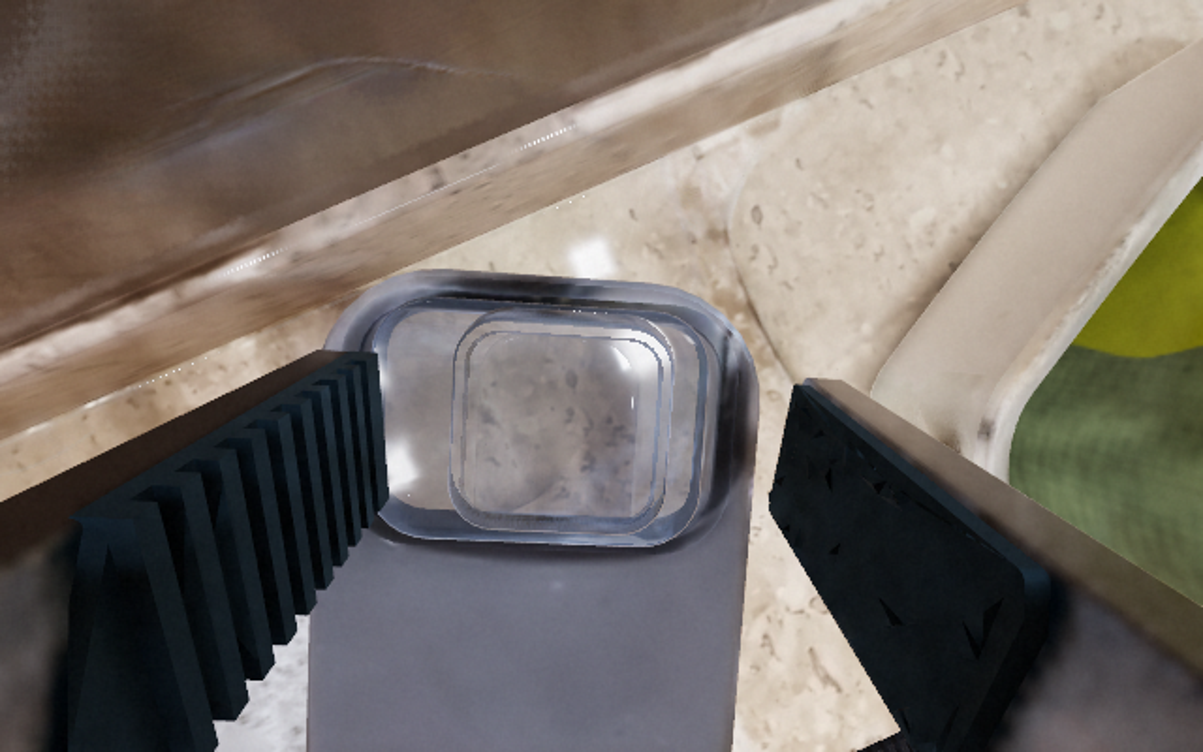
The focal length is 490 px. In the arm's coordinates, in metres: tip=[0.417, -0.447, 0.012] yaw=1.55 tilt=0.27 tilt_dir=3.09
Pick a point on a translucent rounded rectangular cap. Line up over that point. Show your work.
Translucent rounded rectangular cap: pixel (549, 420)
Where the gripper would land: (580, 427)
Error right in the image ~ -0.005 m
Error up in the image ~ 0.001 m
Image right, in the arm's axes = (cos(yaw), sin(yaw)) = (cos(1.55), sin(1.55)) = (0.021, 1.000)
Image up, in the arm's axes = (-sin(yaw), cos(yaw)) = (-1.000, 0.021)
Move = error right * image right + error up * image up = -0.005 * (0.021, 1.000) + 0.001 * (-1.000, 0.021) = (-0.001, -0.005) m
New position = tip + move = (0.417, -0.447) + (-0.001, -0.005) = (0.416, -0.452) m
Distance to move = sqrt((-0.001)**2 + (-0.005)**2) = 0.005 m
Lined up before the move (within 0.02 m)? 0.005 < 0.02, so yes
